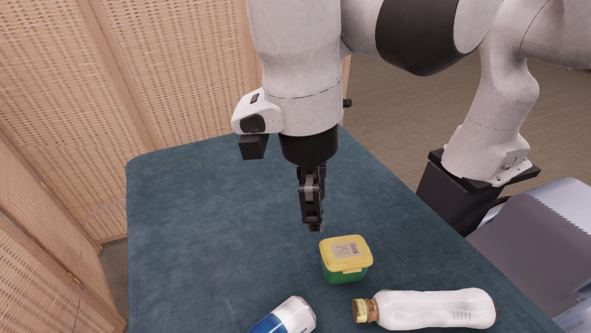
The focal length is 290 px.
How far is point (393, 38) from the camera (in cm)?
23.9
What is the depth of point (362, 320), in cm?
48.6
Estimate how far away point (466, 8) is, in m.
0.210
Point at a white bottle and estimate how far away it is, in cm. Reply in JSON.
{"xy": [409, 316], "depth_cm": 46.7}
